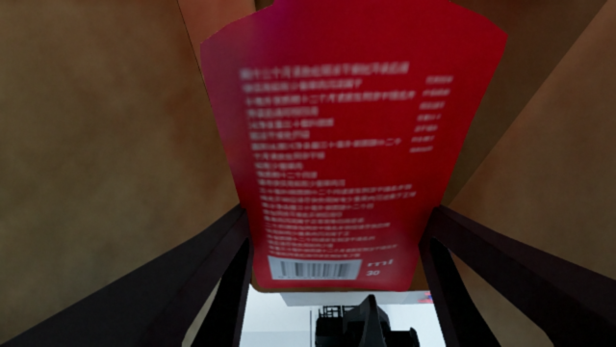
**Question:** For the point at (577, 245) and the red sachet at (349, 160), how much farther from the camera is the first in millimeters?
**Answer:** 23

**Question:** For the point at (482, 293) and the point at (64, 183), how much farther from the camera is the first in millimeters?
**Answer:** 83

**Question:** For the point at (434, 292) and the point at (331, 137), how much farther from the camera is the first in millimeters?
**Answer:** 20

**Question:** Kindly provide the distance between the point at (434, 292) and the red sachet at (349, 160). Answer in millimeters.
**Answer:** 55

**Question:** What's the distance between the point at (64, 183) and the point at (331, 137) in millimeters?
**Answer:** 69

